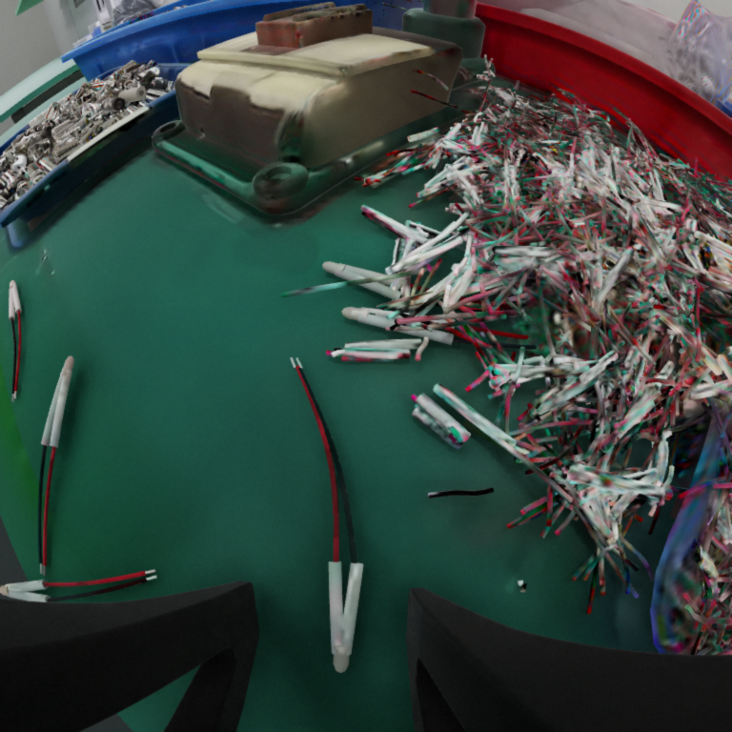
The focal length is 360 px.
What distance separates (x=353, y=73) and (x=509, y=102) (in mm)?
94

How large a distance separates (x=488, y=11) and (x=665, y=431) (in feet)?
0.844

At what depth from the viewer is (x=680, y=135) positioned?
5.29 inches

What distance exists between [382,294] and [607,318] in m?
0.060

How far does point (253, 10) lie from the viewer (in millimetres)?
155

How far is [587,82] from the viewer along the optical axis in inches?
6.01

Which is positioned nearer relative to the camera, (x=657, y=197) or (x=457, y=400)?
(x=457, y=400)

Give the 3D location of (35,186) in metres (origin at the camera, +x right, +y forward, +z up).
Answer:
(-0.160, 0.106, 0.087)

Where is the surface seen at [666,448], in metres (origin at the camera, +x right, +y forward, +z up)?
(0.072, 0.063, -0.020)

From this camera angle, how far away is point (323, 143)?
104mm

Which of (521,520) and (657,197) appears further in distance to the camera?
(657,197)

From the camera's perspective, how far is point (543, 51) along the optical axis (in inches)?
6.03

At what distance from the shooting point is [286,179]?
0.103 metres

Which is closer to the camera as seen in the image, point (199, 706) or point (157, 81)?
point (199, 706)

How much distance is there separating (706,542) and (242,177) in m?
0.169

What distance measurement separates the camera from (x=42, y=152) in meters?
0.125

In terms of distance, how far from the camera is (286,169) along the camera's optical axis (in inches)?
4.25
